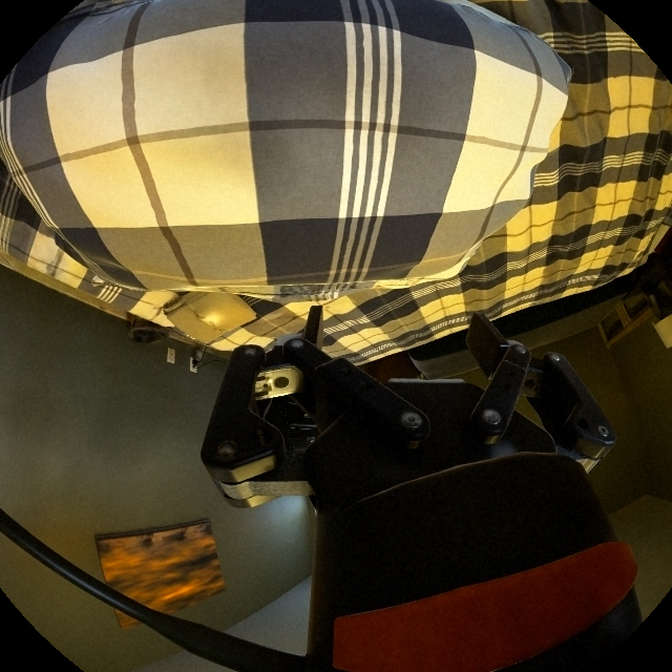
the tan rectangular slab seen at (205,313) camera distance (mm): 679
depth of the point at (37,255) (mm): 342
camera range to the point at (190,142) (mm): 133
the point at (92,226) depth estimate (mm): 175
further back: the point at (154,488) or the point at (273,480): point at (154,488)
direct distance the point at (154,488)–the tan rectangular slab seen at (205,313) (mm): 1522
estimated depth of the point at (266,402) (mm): 116
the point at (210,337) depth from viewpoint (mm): 792
